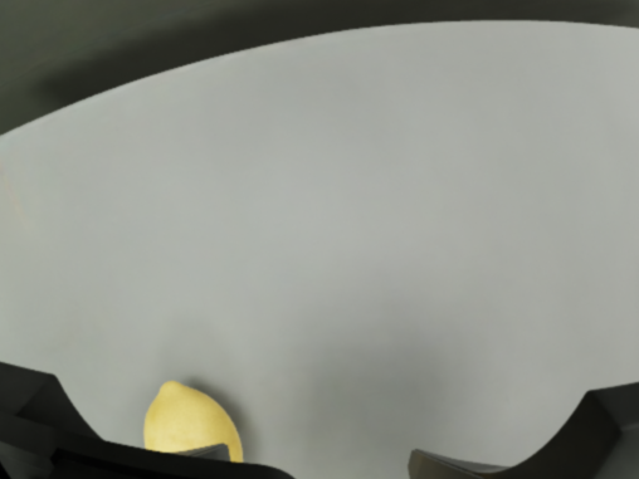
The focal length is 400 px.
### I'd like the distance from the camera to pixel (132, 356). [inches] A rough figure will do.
10 inches

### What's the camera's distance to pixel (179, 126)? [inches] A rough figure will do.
11 inches

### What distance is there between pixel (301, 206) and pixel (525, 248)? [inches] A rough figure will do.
7 inches

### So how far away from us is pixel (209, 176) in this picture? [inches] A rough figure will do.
11 inches

